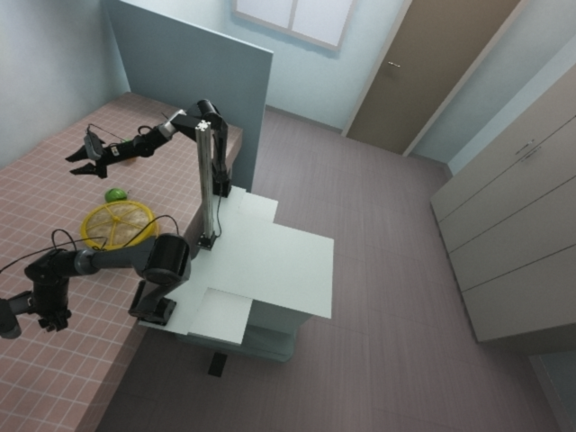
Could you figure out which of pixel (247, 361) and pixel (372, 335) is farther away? Pixel (372, 335).
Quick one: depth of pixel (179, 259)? 476mm.
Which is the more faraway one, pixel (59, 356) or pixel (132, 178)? Pixel (132, 178).
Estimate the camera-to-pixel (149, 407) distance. 1139mm.
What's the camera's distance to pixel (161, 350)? 1288mm.
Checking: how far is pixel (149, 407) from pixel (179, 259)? 1195mm.
